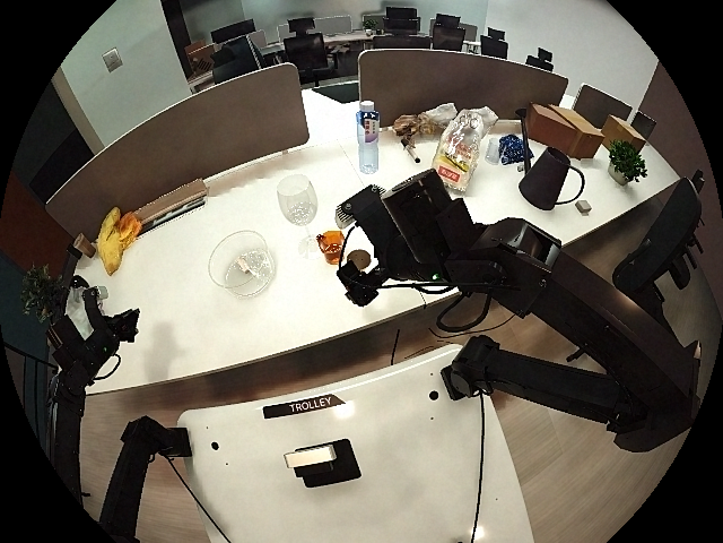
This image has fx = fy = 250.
- Quick one: depth of the clear round container at (x=228, y=251) in centimeters? Leave out the unit.
= 56.9
- Looking at this photo, is the blue water bottle at (x=364, y=140) farther from the camera than the plant at (x=621, y=174)? Yes or no?
= no
- Depth of the point at (x=260, y=415) from the viewer in centimeters? Leave out the unit.
= 41.7
- Quick check: how far is the blue water bottle at (x=364, y=140) from the clear wine glass at (x=293, y=192) in centimeters? Leave out the unit.
= 28.1
- Give the depth of the point at (x=322, y=210) relative to the camera. Give it in centimeters. Leave out the unit.
= 67.1
- Give the depth of the clear plastic bag at (x=461, y=165) relative to the camera. Give it in centimeters. Leave out the unit.
= 64.1
